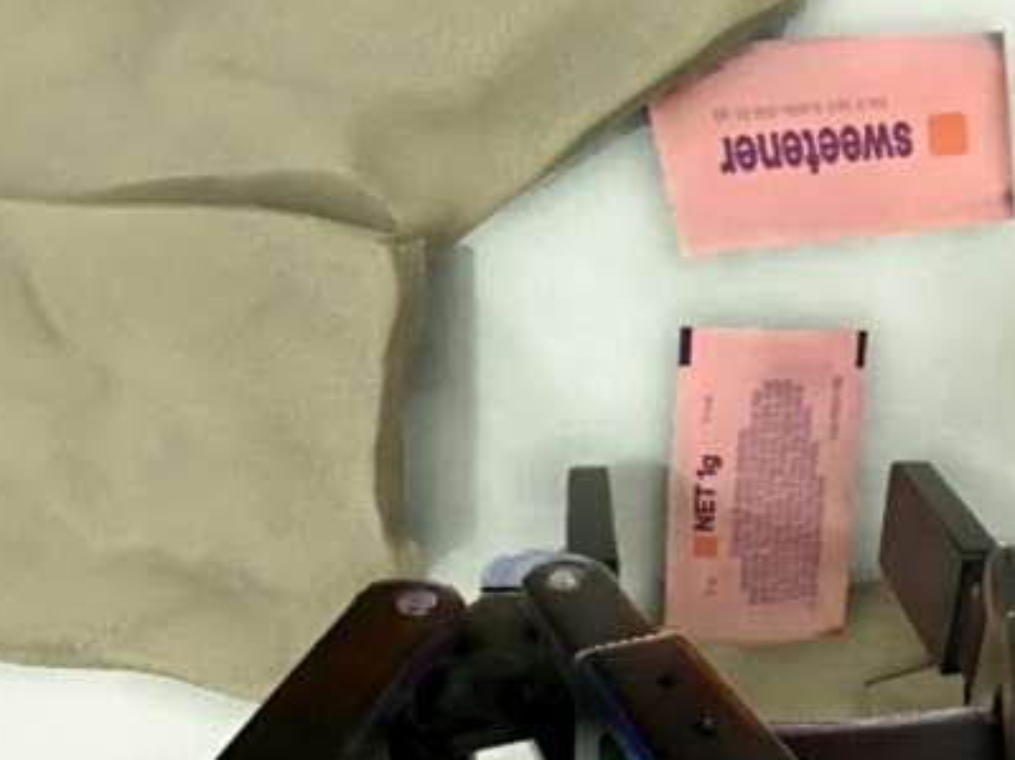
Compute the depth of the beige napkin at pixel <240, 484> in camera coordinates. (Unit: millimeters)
Somewhere near 165 mm.
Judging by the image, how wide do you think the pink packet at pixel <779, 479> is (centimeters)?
3.5 cm wide.
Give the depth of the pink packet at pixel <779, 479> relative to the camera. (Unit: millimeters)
The pink packet at pixel <779, 479> sits about 175 mm away.
